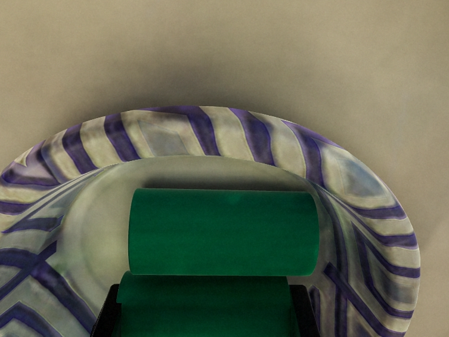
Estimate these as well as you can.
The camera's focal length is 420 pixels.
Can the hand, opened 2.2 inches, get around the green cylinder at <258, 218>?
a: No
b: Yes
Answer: b
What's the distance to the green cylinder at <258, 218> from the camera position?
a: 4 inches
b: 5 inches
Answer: b
